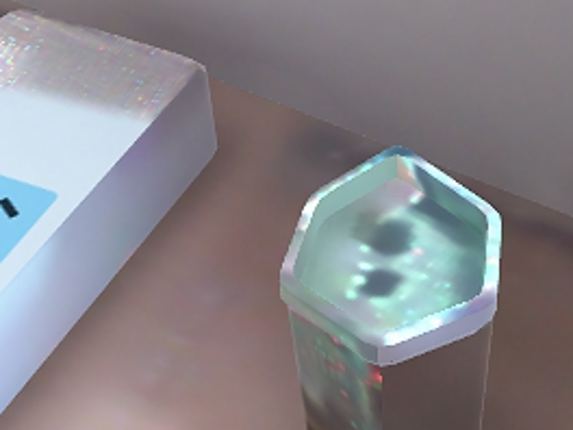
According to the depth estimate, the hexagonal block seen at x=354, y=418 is 26cm from the camera.
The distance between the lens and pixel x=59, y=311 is 31cm.
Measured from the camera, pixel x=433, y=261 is 26cm away.
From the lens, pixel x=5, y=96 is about 34cm away.
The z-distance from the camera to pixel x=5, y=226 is 31cm.
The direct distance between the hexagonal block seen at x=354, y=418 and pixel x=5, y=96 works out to 13cm.
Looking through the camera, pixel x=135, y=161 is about 33cm away.
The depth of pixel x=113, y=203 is 32cm.
